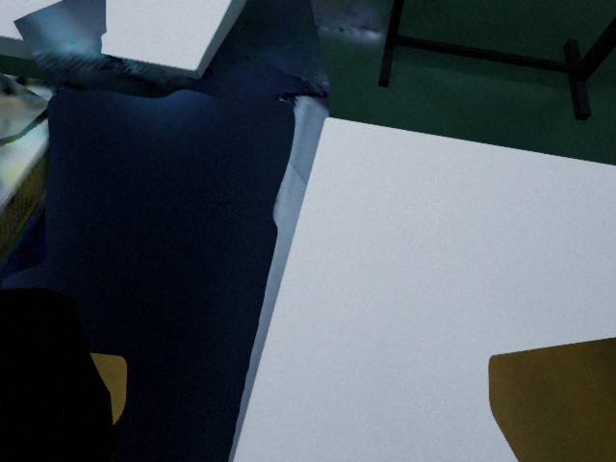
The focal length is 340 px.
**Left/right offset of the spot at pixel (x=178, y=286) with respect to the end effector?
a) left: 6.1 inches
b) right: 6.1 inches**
a

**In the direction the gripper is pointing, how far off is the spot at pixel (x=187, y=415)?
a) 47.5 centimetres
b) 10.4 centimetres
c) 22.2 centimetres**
c

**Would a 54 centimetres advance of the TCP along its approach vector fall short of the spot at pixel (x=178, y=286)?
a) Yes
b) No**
b

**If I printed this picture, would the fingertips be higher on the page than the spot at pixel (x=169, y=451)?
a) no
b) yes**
b

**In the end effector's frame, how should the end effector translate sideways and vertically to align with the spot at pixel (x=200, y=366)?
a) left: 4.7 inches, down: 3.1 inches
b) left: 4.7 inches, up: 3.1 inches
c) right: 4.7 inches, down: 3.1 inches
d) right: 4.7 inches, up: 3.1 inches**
a

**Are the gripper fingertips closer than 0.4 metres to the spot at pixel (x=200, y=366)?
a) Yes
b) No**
a

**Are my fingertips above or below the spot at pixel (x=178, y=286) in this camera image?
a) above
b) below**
b

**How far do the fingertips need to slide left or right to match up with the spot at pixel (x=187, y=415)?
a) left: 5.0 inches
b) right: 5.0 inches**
a

